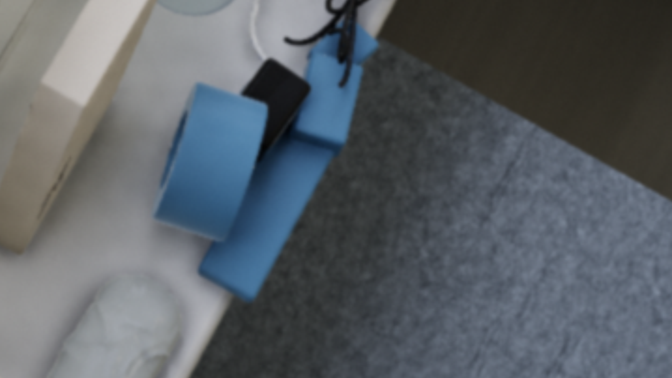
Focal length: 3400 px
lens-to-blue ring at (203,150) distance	1.8 m.
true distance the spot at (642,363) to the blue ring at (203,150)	0.5 m.
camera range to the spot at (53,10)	1.9 m.
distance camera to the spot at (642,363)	2.2 m.
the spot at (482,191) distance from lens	2.2 m.
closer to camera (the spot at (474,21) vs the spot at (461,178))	The spot at (461,178).
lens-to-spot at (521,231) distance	2.2 m.
